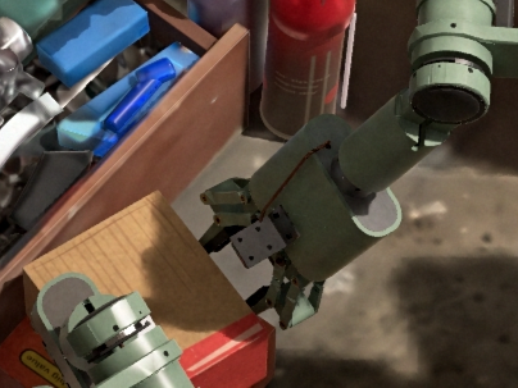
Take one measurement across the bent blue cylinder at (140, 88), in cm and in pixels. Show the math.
Physical size ≈ 7.7 cm
Edges: (104, 125), (170, 59)
Apparent size = √((170 - 104)² + (125 - 59)²) = 93 px
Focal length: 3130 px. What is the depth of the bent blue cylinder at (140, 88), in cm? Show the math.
Distance = focal length · physical size / apparent size = 3130 · 7.7 / 93 = 259.2 cm
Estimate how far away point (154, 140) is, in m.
2.489
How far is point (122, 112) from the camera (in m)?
2.507
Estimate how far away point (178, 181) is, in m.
2.589
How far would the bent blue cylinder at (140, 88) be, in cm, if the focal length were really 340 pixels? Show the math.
Distance = focal length · physical size / apparent size = 340 · 7.7 / 93 = 28.2 cm
